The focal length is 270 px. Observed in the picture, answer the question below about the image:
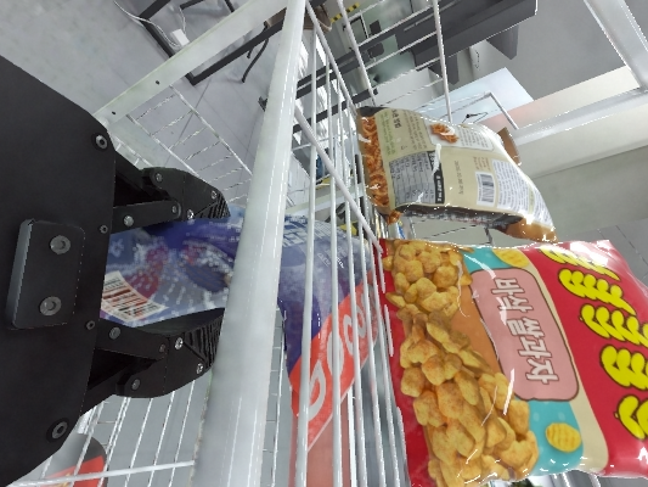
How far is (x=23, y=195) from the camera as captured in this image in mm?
52

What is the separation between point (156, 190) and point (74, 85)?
1.221 meters

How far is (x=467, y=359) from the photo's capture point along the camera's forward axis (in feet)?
0.525

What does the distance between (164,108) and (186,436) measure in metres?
1.354

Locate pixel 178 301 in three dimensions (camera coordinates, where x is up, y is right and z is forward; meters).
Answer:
(-0.037, -0.094, 0.173)

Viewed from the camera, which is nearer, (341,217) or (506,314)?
(506,314)

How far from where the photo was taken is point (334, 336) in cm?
10.9

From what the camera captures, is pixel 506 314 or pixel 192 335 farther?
pixel 506 314

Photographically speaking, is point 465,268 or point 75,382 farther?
point 465,268

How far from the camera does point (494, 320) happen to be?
167 mm

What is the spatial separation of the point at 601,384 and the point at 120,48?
1641mm

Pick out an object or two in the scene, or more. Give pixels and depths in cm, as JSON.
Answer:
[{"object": "white wire rack", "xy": [238, 458], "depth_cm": 4.7}, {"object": "red snack bag", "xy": [512, 367], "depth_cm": 15.1}, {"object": "table", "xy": [189, 74], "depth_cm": 141.1}]

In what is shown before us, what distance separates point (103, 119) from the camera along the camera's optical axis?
31.1cm

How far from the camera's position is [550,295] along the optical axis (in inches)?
6.93

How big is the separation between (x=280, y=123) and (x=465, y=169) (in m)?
0.192

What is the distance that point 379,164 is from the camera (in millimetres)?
260

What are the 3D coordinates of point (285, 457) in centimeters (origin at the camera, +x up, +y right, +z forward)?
(-107.9, -19.8, 136.5)

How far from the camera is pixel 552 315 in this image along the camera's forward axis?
16.9 cm
